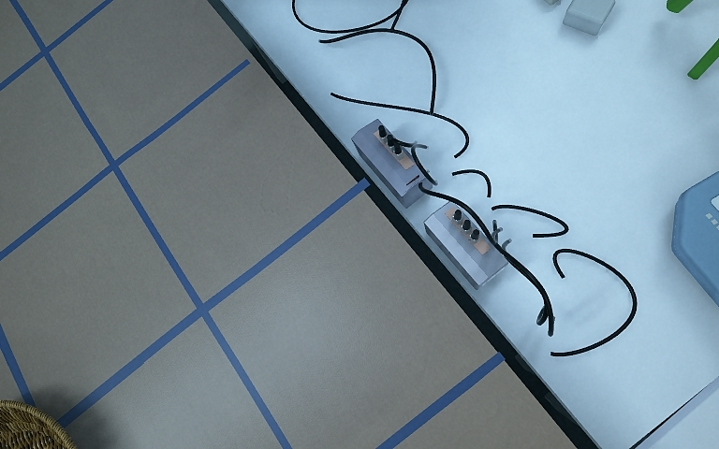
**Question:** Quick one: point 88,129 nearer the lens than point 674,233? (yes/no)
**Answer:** No.

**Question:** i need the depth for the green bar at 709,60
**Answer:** In camera coordinates, the green bar at 709,60 has a depth of 54.3 centimeters.

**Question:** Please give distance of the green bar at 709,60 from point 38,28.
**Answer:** Point 38,28 lies at a distance from the green bar at 709,60 of about 92.6 centimeters.

